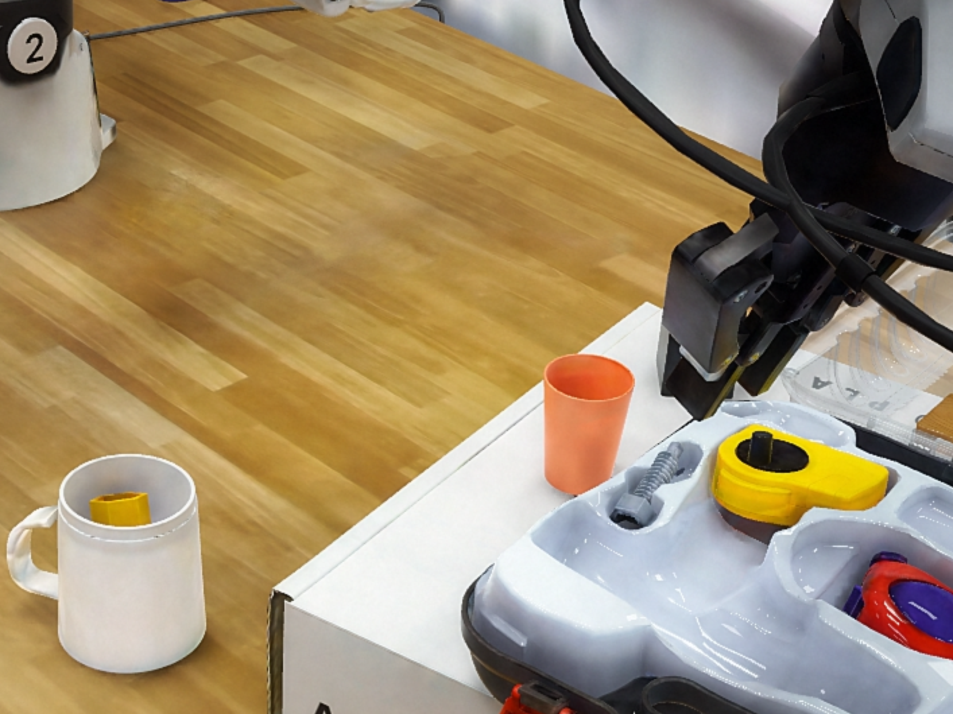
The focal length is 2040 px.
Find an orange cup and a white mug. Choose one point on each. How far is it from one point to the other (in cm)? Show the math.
Orange cup: pixel (595, 433), depth ≈ 88.8 cm
White mug: pixel (116, 582), depth ≈ 95.0 cm
Offset across the image ≈ 22.4 cm
Depth offset = 95.0 − 88.8 = 6.2 cm
Straight-line distance = √(offset across the image² + depth offset²) = √(22.4² + 6.2²) = 23.2 cm
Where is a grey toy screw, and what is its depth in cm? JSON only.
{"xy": [659, 474], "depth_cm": 82.6}
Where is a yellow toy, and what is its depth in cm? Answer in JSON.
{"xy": [763, 491], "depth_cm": 82.1}
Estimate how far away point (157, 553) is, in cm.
94.6
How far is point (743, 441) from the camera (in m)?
0.848
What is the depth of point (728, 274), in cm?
66.9
